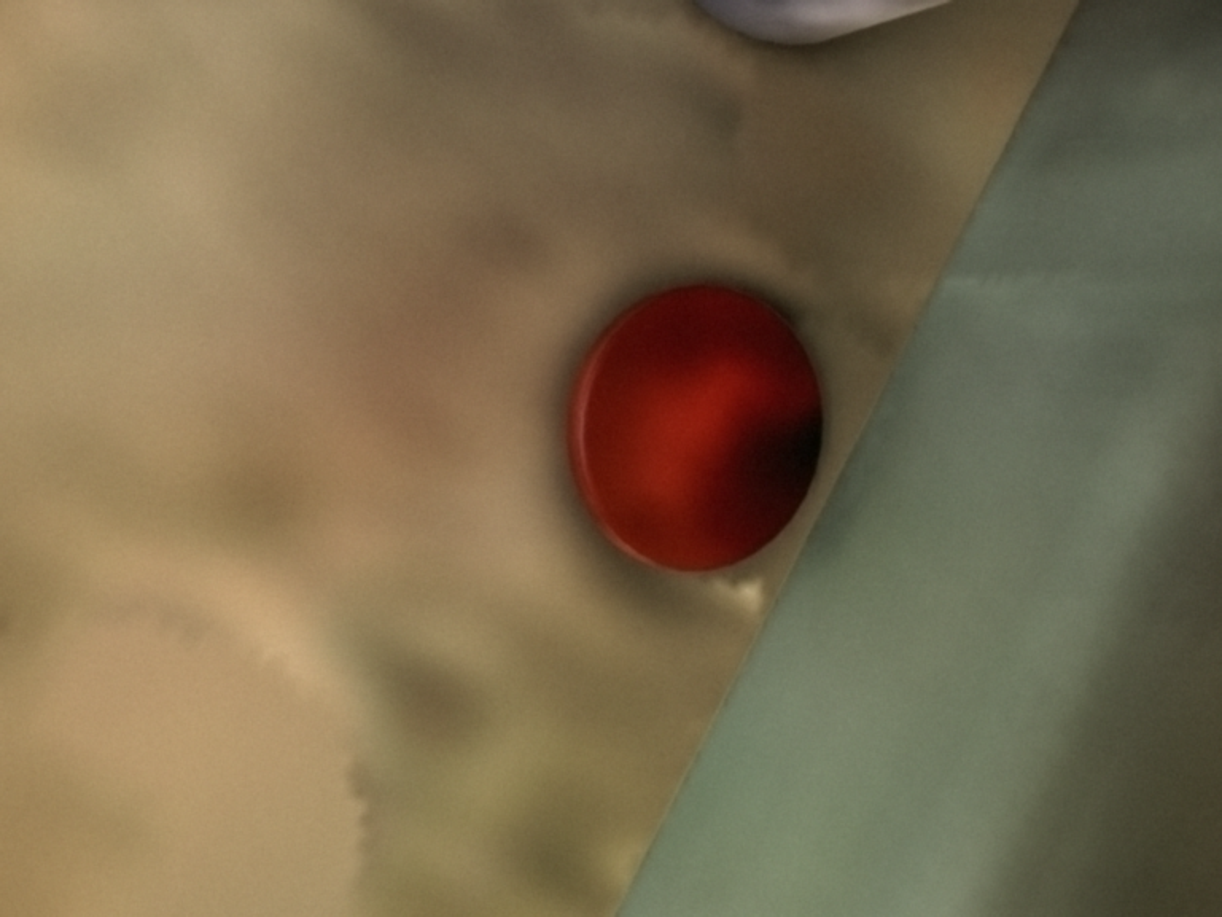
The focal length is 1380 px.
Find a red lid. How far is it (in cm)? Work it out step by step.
Pixel: (683, 373)
Edge pixels: (695, 283), (695, 571)
Size in the image = 571 - 283 = 288 px
Real size ≈ 7.3 cm
Distance from the camera = focal length × real size / size in the image = 1380 × 7.3 / 288 = 35.0 cm
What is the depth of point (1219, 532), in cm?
27.2
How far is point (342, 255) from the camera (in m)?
0.31
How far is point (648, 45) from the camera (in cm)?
34.3
